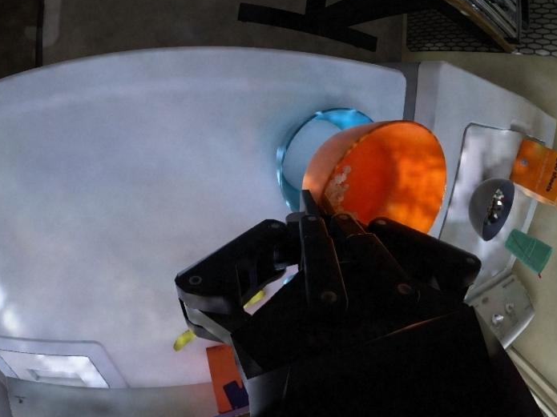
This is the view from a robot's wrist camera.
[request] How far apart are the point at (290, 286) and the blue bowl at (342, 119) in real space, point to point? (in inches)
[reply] ~8.7 inches
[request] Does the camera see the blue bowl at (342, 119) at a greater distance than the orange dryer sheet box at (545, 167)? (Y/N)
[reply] N
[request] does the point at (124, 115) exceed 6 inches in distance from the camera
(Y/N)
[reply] Y
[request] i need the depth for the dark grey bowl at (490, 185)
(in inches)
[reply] ~14.1 inches
